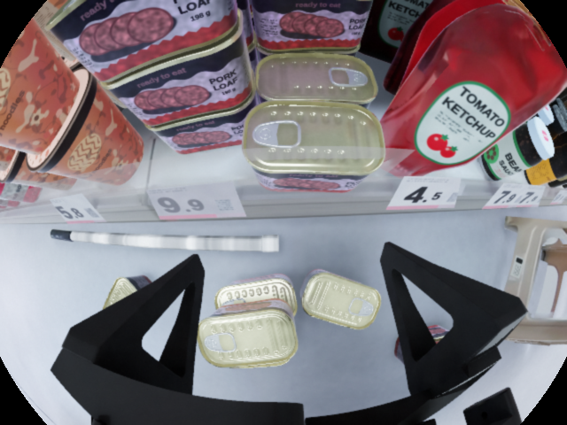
need distance the white rod at [72, 235] to the surface at [341, 19]
(in m)
0.543
Is the white rod at [72, 235] located more distant from the camera compared to the surface at [234, 319]?
yes
Measure how far the surface at [195, 292] and the surface at [414, 369] are from each other. (in m)
0.112
Which is nearer to the camera, would you say: the surface at [431, 35] or the surface at [341, 19]?
surface at [431, 35]
Which is nearest the camera out of the surface at [351, 26] and the surface at [97, 74]?
surface at [97, 74]
How distant is the surface at [431, 35] from the surface at [351, 26]? (in m)
0.068
